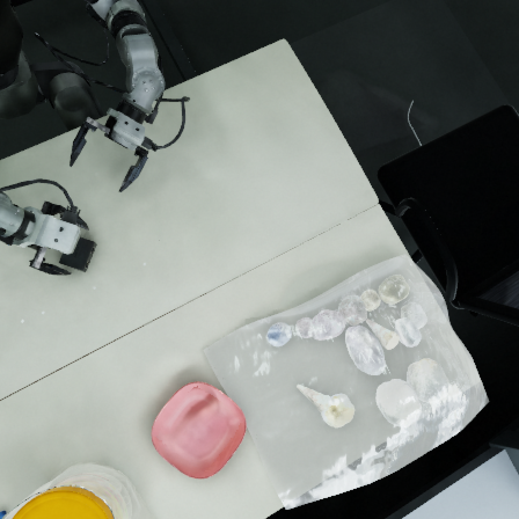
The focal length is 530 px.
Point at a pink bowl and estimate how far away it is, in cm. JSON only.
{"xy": [191, 438], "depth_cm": 91.9}
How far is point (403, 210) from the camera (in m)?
1.361
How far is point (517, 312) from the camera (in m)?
1.209
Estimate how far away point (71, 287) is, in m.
0.947
